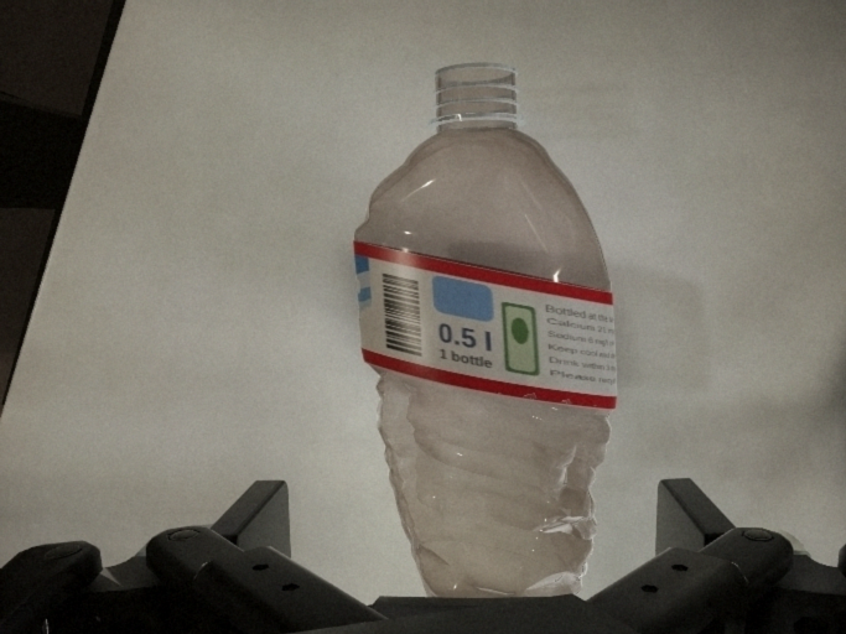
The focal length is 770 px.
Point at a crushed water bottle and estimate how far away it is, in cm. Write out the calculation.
Position in the image: (499, 326)
Endpoints: (360, 340), (614, 322)
Apparent span = sqrt((614 - 360)^2 + (340 - 322)^2) = 255 px
Real span ≈ 7.8 cm
Depth = focal length * real span / apparent span = 770 * 7.8 / 255 = 23.6 cm
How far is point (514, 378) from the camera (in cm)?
22.7
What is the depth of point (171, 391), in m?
0.28
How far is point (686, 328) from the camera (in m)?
0.28
